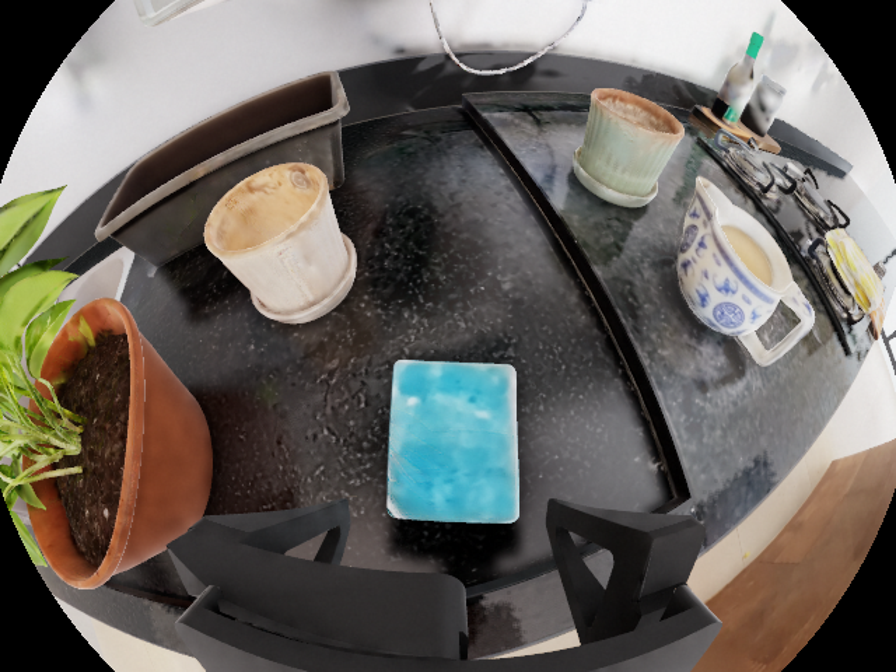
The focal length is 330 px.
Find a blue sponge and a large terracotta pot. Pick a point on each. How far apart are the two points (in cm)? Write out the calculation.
Blue sponge: pixel (433, 459), depth ≈ 18.5 cm
Large terracotta pot: pixel (126, 419), depth ≈ 13.7 cm
Offset in the image plane ≈ 20.7 cm
Depth offset = 18.5 − 13.7 = 4.8 cm
Distance = √(offset in the image plane² + depth offset²) = √(20.7² + 4.8²) = 21.2 cm
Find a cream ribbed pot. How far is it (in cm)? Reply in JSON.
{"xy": [259, 247], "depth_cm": 16.9}
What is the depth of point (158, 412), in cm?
13.8
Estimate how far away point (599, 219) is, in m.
0.28
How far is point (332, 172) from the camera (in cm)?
30.7
